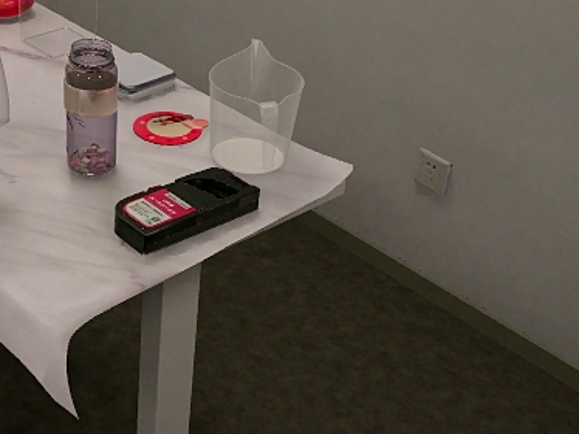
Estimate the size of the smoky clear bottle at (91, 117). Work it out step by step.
True size ≈ 20.8 cm
Endpoints: (91, 38), (91, 176)
Apparent size = 176 - 38 = 138 px
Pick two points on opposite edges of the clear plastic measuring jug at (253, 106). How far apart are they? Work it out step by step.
True size ≈ 13.6 cm
Endpoints: (210, 106), (298, 106)
Apparent size = 298 - 210 = 88 px
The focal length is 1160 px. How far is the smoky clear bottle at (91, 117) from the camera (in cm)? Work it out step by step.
Depth = focal length * true size / apparent size = 1160 * 20.8 / 138 = 174.8 cm
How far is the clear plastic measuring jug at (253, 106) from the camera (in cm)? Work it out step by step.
Depth = focal length * true size / apparent size = 1160 * 13.6 / 88 = 179.3 cm
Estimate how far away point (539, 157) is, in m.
2.434
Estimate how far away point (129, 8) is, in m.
3.306
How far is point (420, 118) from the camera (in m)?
2.641
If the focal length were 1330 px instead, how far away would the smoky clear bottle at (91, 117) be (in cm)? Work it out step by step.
Depth = focal length * true size / apparent size = 1330 * 20.8 / 138 = 200.5 cm
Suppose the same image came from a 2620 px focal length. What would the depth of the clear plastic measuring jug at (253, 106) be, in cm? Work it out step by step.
Depth = focal length * true size / apparent size = 2620 * 13.6 / 88 = 404.9 cm
